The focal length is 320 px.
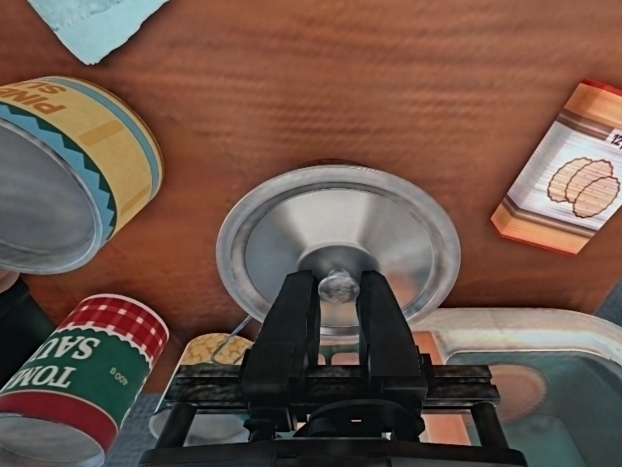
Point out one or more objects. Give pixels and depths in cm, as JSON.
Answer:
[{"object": "tomato sauce can", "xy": [83, 371], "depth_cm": 18.6}]

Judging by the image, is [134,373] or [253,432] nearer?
[253,432]

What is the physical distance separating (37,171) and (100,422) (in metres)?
0.13

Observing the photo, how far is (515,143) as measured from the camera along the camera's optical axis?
0.14 metres

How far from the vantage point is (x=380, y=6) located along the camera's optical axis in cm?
11.9

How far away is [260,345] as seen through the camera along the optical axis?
0.10 meters

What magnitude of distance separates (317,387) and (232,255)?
0.06 meters

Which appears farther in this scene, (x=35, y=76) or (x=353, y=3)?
(x=35, y=76)

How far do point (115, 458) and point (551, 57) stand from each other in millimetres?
387

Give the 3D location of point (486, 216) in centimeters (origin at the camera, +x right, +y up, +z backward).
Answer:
(9.9, 1.0, -16.5)

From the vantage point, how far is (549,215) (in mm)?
144

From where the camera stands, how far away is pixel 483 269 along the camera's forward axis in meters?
0.19

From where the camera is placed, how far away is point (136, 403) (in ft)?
1.01

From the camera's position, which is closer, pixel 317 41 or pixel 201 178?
pixel 317 41

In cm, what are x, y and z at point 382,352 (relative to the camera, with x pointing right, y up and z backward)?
(2.2, -3.6, -9.3)

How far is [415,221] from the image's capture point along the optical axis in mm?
116

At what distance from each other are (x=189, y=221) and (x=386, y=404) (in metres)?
0.15

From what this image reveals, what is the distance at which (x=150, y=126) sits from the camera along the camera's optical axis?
15.9 cm
